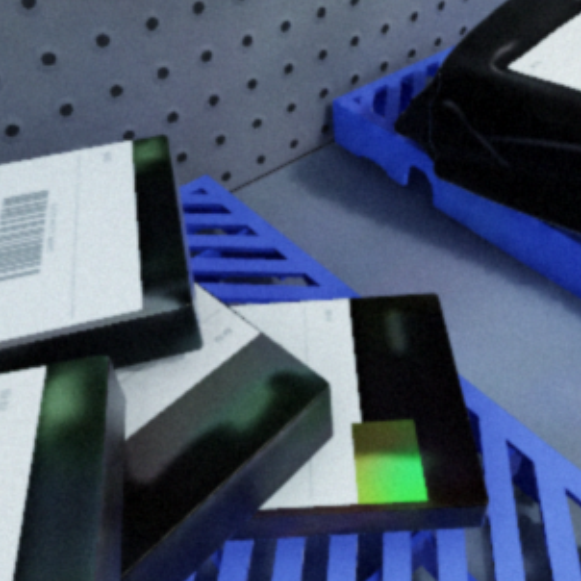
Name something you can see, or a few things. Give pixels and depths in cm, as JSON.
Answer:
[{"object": "flat black box", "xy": [383, 349], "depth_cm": 20.7}]

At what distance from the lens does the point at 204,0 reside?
299 millimetres

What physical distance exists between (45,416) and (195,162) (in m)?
0.234

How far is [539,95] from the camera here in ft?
0.834

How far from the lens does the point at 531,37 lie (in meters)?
0.285

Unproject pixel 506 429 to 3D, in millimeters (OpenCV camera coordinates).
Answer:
(71, 45, 214)

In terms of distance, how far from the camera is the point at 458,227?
0.338 m

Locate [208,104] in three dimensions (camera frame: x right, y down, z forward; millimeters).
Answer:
(-43, -99, 336)

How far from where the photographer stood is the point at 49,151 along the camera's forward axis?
296mm

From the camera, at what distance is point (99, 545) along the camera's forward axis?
4.76 inches

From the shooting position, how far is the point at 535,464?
20.5 centimetres

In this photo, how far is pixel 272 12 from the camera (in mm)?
327
